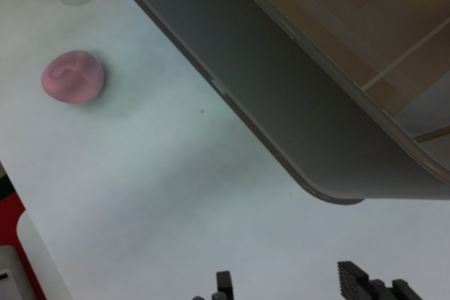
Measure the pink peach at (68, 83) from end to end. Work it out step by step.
Actual span ≈ 6.3 cm
Opposite edges: (54, 98), (95, 57)
Apparent span = sqrt((95 - 54)^2 + (98 - 57)^2) = 58 px
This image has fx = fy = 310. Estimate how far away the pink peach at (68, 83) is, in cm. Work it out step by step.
Depth = focal length * actual span / apparent span = 310 * 6.3 / 58 = 33.7 cm
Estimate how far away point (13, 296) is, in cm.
65.0
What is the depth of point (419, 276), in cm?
29.5
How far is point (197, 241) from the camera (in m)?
0.32
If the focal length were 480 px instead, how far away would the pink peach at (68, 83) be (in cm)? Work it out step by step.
Depth = focal length * actual span / apparent span = 480 * 6.3 / 58 = 52.1 cm
